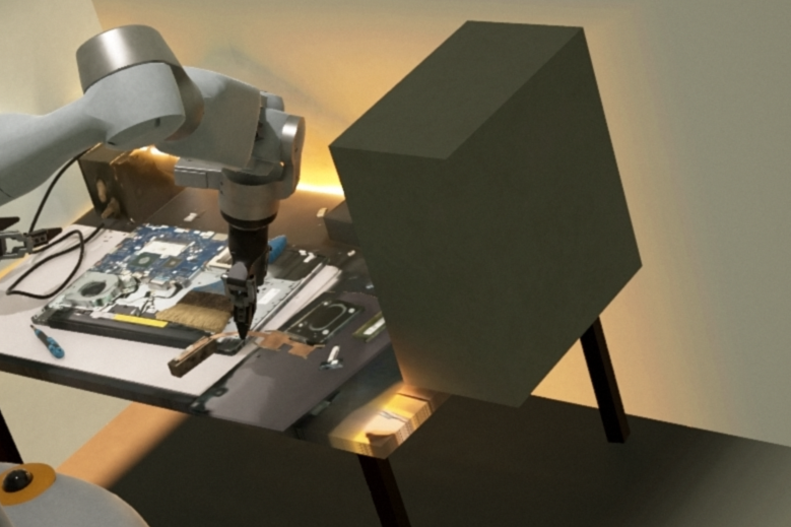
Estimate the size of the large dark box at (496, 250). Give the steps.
Physical size ≈ 42.9 cm
Opposite edges: (444, 41), (532, 392)
Size in pixels = sqrt((532 - 444)^2 + (392 - 41)^2) = 362 px
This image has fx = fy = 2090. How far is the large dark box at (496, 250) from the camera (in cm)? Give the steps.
Distance from the camera = focal length * physical size / size in pixels = 2090 * 42.9 / 362 = 247.7 cm
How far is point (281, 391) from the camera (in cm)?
257.4
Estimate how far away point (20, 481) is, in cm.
269.3
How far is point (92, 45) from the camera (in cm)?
207.1
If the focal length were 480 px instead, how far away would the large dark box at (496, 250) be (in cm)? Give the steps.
Distance from the camera = focal length * physical size / size in pixels = 480 * 42.9 / 362 = 56.9 cm
